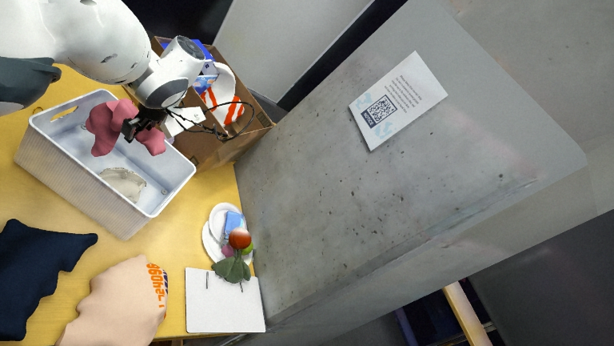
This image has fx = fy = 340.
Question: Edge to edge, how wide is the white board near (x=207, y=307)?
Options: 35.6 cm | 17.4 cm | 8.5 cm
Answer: 17.4 cm

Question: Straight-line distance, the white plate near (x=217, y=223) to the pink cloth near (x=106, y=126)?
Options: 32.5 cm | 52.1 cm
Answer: 52.1 cm

